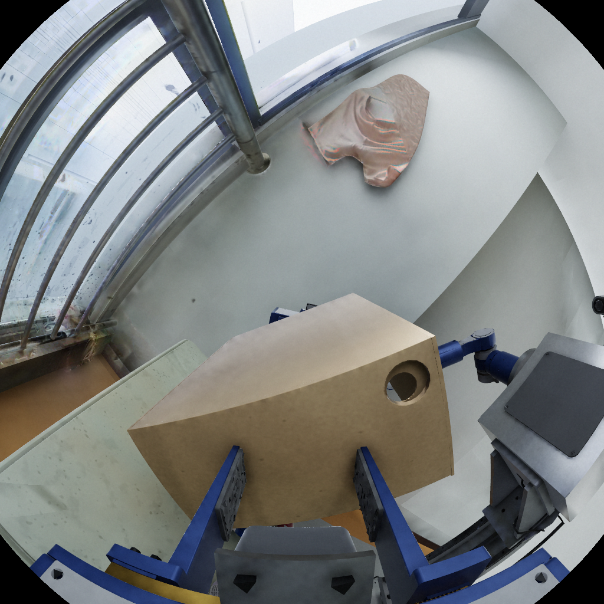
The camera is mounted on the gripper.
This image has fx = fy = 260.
What distance separates point (x=207, y=500) from the camera, in centimeters? A rough figure will do. Digits only. 8
From the camera's point of view, is the crumpled pinkish-beige fabric at (x=397, y=101) or point (x=121, y=365) farther away? point (x=121, y=365)
the depth at point (x=183, y=482), in centimeters? A rough figure will do. Digits only. 14
From this vantage point, how far off is point (x=429, y=448), in centimeters? A rough figure will do. Digits only. 13
